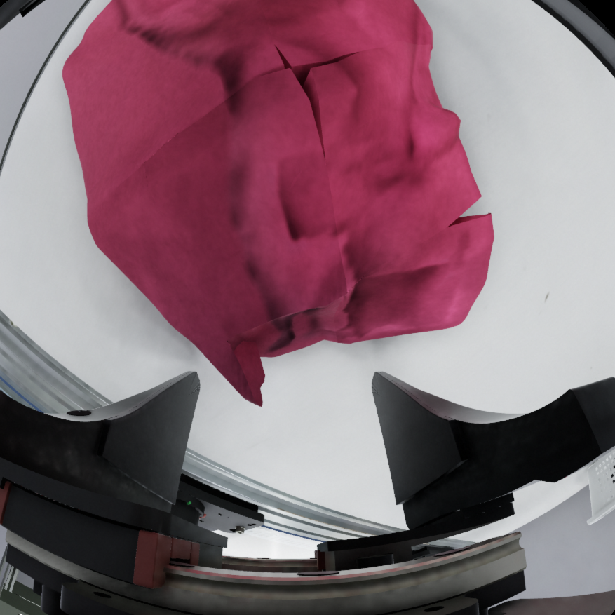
Operator: What's the camera depth reading for the white plastic basket at pixel x=592, y=474?
Robot: approx. 326 millimetres
Operator: Estimate the distance from the camera to the point at x=251, y=343.
Robot: approx. 118 millimetres
Operator: How far back from the lens is the point at x=522, y=188?
Robot: approx. 115 millimetres
